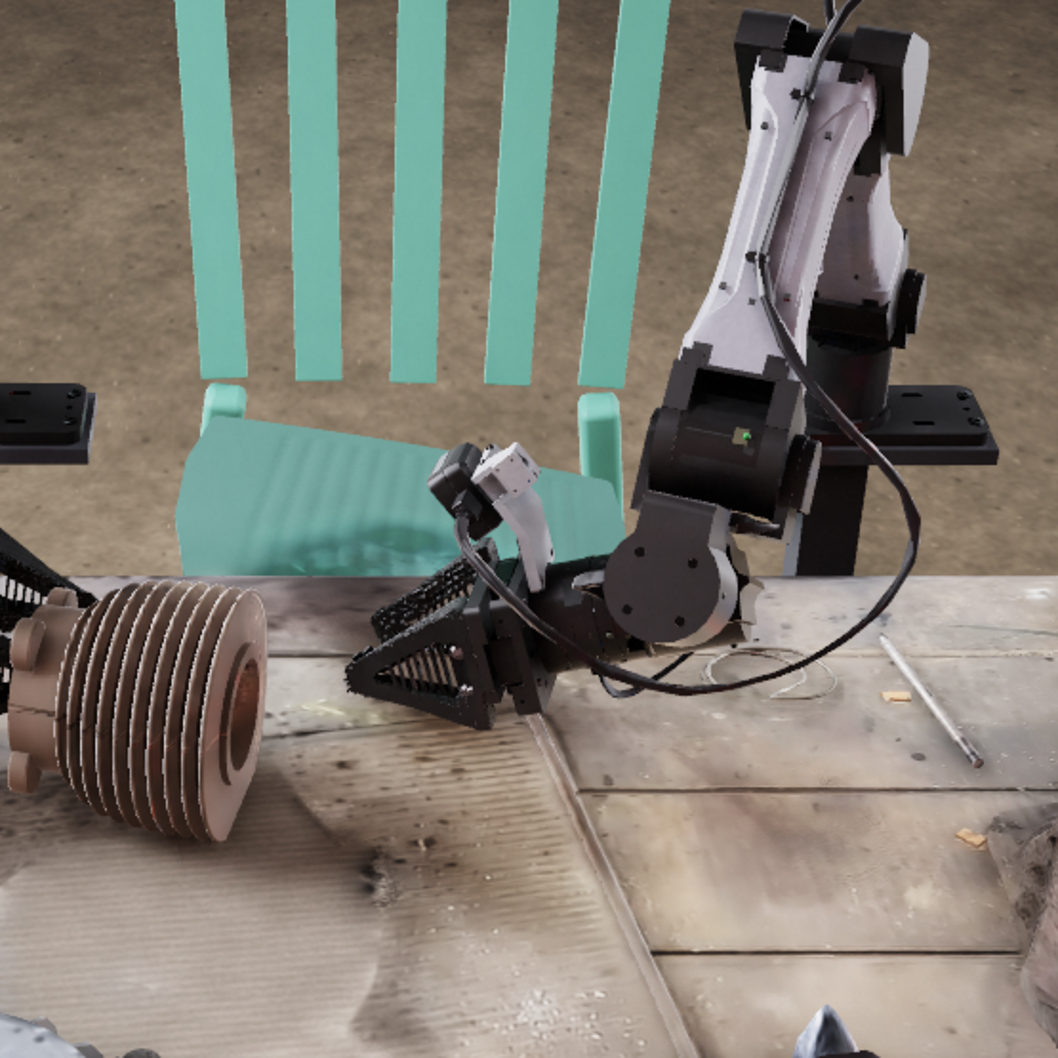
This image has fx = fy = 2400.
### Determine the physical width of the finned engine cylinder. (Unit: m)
About 0.14 m.

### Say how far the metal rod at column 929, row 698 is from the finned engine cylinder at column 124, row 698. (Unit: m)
Roughly 0.48 m in a straight line.

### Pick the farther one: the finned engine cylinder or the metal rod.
My answer is the metal rod.

